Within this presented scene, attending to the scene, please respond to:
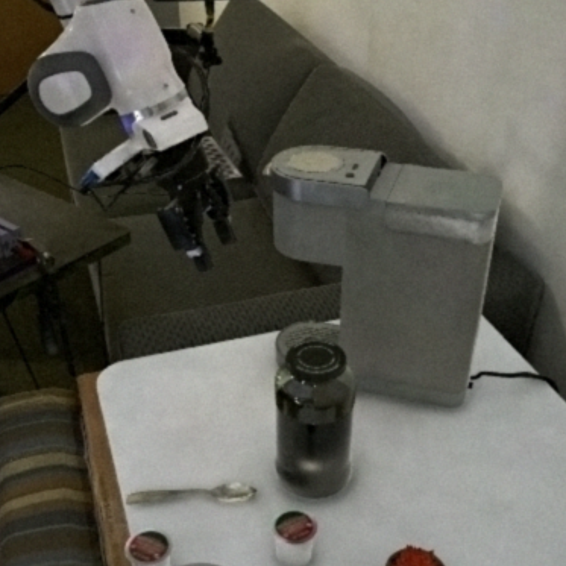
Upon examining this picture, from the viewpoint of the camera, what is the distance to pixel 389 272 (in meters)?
0.99

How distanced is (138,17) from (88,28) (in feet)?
0.19

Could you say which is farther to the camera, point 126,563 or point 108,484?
point 108,484

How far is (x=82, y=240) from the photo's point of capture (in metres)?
1.38

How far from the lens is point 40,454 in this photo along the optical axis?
106.6 cm

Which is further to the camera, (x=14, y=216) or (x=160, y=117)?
(x=14, y=216)

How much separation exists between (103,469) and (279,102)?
1.31 m

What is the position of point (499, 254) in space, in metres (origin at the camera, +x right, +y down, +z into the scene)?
(0.404, -0.053, 1.523)

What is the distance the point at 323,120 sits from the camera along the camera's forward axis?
6.270ft

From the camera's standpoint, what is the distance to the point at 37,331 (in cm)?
241.2

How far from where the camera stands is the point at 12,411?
114.8cm

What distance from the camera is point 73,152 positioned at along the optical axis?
8.092 feet

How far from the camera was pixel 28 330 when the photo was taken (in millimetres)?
2419

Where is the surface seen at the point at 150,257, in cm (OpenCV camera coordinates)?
(-31.0, -6.0, 189.0)

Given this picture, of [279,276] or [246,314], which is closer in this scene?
[246,314]

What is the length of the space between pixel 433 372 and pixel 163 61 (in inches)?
20.15

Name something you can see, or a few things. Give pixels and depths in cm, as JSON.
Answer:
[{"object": "gray coffee maker", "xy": [405, 314], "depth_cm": 101.4}]

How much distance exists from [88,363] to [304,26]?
4.029ft
